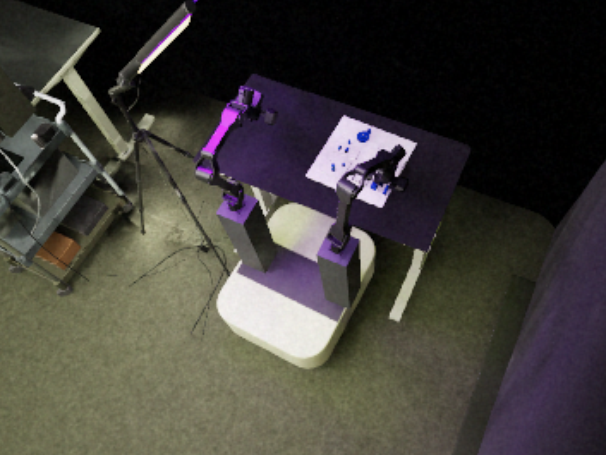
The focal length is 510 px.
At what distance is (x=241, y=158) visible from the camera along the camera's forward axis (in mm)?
2430

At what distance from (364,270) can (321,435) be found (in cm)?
88.9

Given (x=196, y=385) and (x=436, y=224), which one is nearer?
(x=436, y=224)

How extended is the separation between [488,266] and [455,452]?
106.2cm

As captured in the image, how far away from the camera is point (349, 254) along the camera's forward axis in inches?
84.38

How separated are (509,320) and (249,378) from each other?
1.478 metres

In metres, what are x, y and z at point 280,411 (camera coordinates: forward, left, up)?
(2.704, 0.117, -0.980)

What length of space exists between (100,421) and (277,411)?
956 millimetres

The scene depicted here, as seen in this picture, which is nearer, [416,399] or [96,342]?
[416,399]

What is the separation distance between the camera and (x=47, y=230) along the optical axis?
2.810 m

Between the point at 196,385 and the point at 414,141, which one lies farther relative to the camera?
the point at 196,385

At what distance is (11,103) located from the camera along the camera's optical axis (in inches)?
98.74

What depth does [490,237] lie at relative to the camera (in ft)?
9.942

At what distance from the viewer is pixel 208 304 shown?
3027 mm

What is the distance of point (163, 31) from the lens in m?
1.756

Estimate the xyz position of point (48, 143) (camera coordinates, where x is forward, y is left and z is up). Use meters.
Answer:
(2.618, 1.244, 0.412)

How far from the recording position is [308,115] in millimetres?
2507
